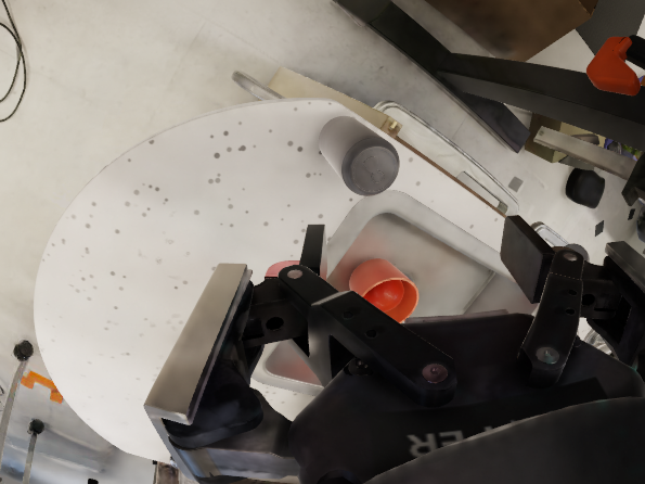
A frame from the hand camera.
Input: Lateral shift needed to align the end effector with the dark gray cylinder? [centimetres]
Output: To be in line with the dark gray cylinder, the fingertips should slide 2.5 centimeters left.
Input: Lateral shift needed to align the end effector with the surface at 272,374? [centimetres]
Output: To be in line with the surface at 272,374, the fingertips should slide 8.4 centimeters left.
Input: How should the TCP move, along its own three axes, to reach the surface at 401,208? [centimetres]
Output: In the end effector's own frame, reaching the surface at 401,208 takes a move of 0.6 centimeters right, 2.2 centimeters down and 7.0 centimeters forward.
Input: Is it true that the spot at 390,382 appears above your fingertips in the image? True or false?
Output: False.
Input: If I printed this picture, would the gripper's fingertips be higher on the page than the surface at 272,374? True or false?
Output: True.
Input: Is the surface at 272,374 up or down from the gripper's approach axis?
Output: For pointing at the surface at 272,374, the required vertical shift in the gripper's own frame is down.
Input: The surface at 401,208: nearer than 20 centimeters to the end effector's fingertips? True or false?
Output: True.
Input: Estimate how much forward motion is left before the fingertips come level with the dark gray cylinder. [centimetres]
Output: The remaining forward travel before the fingers are even with the dark gray cylinder is 0.5 centimeters.
